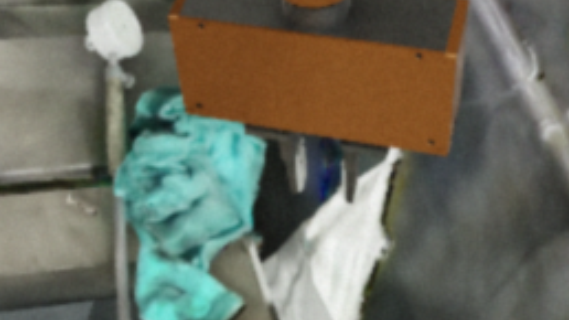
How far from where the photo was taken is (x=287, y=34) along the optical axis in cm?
61.5

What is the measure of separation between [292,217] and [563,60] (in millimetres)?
530

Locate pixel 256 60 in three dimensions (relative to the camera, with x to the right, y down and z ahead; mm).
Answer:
(-15, -55, 638)

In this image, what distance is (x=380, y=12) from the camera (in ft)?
2.035

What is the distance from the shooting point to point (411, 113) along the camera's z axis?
0.641 meters

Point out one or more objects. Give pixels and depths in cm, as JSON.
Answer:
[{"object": "turquoise rag", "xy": [212, 177], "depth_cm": 98.1}]

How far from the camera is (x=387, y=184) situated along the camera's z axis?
106.5 centimetres

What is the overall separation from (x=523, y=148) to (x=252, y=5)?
35.9 centimetres

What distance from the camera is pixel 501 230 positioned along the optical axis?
95.5 cm

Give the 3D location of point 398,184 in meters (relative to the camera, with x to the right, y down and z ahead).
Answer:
(0.105, 0.022, 1.103)

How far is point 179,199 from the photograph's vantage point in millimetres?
948

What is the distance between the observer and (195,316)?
0.924m

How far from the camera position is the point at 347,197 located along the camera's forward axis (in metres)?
0.741
